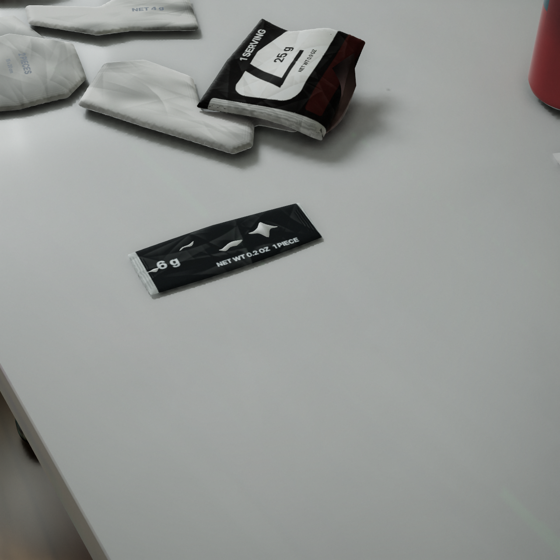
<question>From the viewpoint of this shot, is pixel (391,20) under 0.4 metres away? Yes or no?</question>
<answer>No</answer>
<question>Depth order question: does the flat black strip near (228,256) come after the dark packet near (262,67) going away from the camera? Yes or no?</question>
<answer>No</answer>
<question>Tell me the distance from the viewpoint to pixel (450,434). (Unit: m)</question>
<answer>~0.563 metres</answer>
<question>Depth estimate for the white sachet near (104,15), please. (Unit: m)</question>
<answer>~0.838 metres</answer>
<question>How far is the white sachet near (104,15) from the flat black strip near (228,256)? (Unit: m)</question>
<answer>~0.283 metres</answer>
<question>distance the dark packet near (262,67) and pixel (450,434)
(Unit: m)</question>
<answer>~0.319 metres</answer>
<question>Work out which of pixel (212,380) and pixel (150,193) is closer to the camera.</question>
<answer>Pixel (212,380)</answer>
